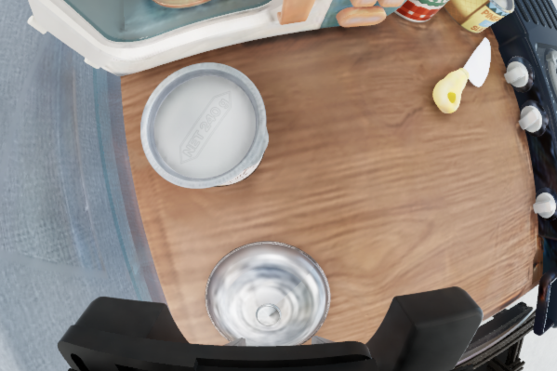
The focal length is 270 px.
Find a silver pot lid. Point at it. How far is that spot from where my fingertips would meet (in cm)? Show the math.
Where the fingertips would meet: pixel (278, 342), depth ~ 14.7 cm
Silver pot lid: pixel (295, 310), depth ~ 17.8 cm
Ahead = object depth - fingertip depth = 17.8 - 14.7 = 3.1 cm
Right of the fingertips ~ 1.2 cm
Down from the fingertips ~ -0.9 cm
Straight-line distance = sqrt(ahead**2 + right**2 + down**2) = sqrt(3.1**2 + 1.2**2 + (-0.9)**2) = 3.4 cm
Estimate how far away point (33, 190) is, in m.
0.23
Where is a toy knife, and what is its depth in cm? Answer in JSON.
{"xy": [445, 102], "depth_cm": 17.1}
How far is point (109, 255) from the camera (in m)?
0.36
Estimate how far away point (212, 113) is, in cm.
13.2
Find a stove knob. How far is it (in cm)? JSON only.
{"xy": [533, 117], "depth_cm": 16.5}
